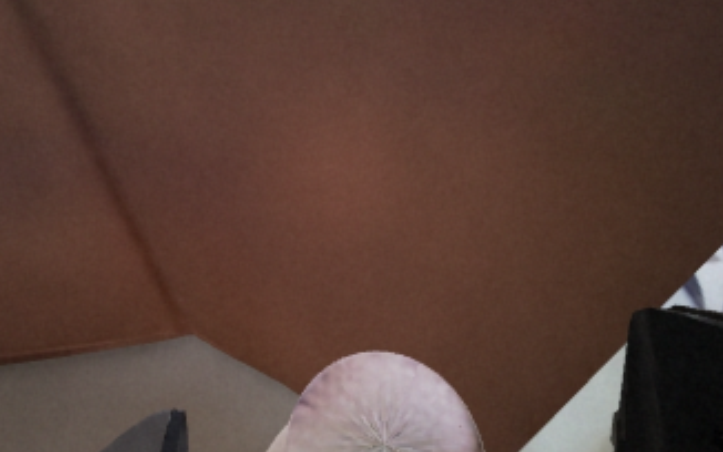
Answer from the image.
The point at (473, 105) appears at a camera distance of 8.4 cm.
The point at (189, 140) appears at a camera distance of 15.1 cm.
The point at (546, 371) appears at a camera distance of 13.7 cm.
